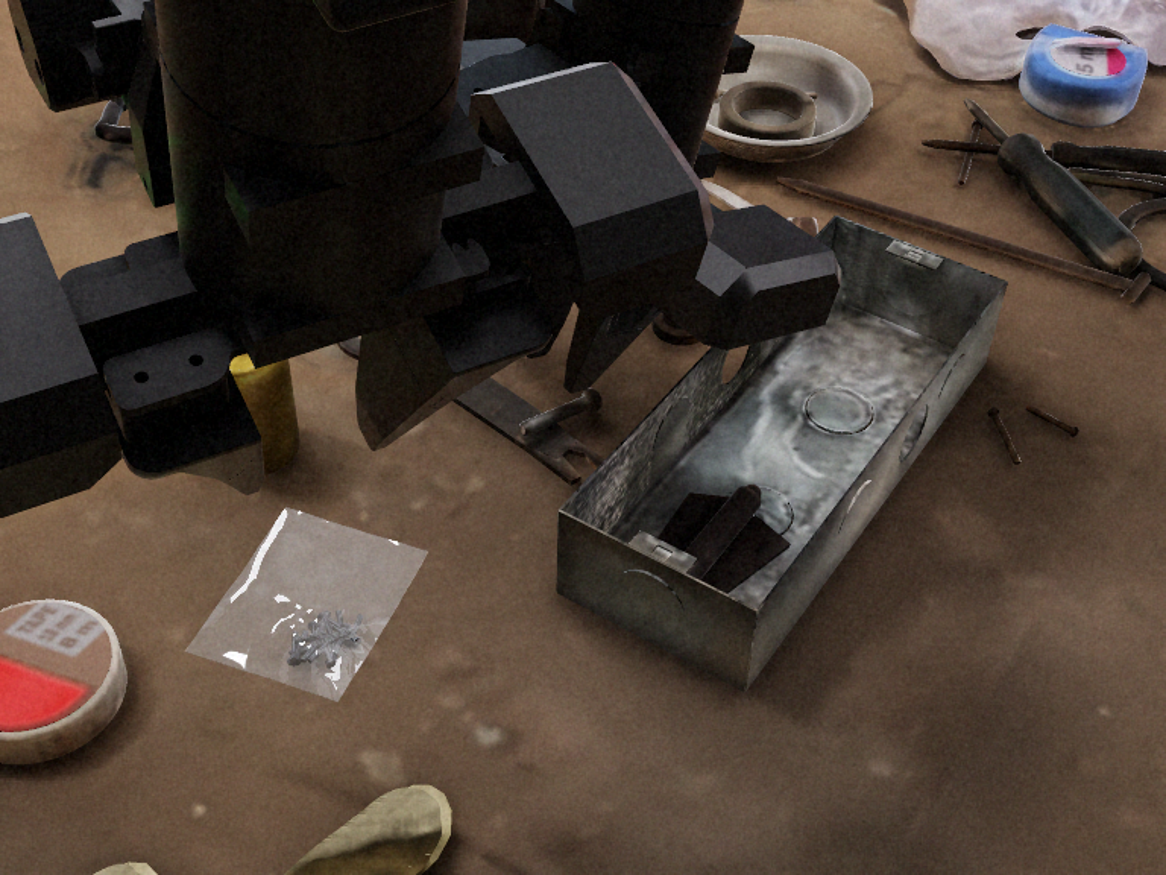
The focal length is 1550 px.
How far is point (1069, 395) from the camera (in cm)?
65.7
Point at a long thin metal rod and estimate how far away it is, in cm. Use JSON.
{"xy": [891, 213], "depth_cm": 73.7}
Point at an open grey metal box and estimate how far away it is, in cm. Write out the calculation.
Pixel: (732, 432)
Edges: (689, 369), (880, 508)
Apparent span = √((880 − 689)² + (508 − 369)²) = 236 px
Real span ≈ 9.1 cm
Distance from the camera = focal length × real span ÷ apparent span = 1550 × 9.1 ÷ 236 = 59.8 cm
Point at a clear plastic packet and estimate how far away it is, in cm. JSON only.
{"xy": [301, 602], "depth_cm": 55.7}
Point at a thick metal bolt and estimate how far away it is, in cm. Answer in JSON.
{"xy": [539, 421], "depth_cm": 62.1}
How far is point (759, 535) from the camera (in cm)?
58.6
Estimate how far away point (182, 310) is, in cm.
33.7
